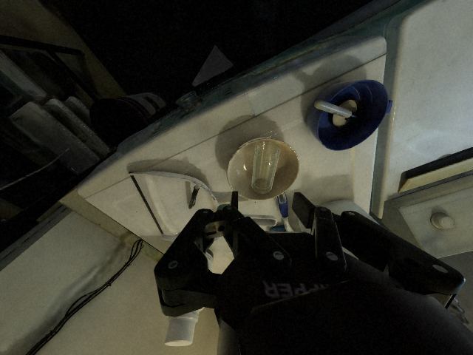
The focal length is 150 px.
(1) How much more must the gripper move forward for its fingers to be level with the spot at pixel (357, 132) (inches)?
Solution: 5.1 inches
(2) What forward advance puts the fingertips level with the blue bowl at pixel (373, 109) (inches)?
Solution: 4.6 inches
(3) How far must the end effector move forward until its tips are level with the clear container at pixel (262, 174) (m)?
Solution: 0.107 meters
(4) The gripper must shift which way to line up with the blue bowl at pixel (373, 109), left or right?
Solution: right
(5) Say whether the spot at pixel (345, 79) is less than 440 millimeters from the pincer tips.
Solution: yes
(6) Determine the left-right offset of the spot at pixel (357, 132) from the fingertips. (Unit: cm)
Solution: 19.1 centimeters to the right
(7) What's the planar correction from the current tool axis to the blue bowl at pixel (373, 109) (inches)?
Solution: 7.8 inches to the right and 4.3 inches up
